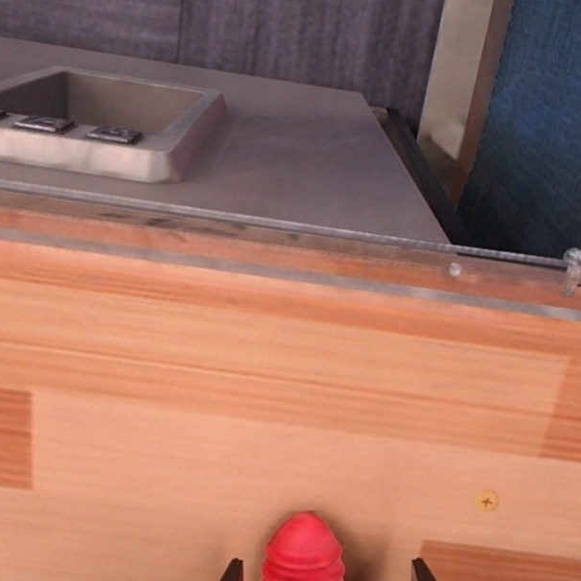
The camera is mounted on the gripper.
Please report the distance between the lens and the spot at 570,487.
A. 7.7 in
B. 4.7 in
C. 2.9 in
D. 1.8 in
A.
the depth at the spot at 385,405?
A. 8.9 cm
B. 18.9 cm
B.
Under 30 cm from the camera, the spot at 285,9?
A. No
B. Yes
A.
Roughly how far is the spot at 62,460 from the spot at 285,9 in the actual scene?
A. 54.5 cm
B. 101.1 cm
A.
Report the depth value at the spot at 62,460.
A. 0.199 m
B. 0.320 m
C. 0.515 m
A.
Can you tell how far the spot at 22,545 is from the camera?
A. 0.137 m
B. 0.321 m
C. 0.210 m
C.
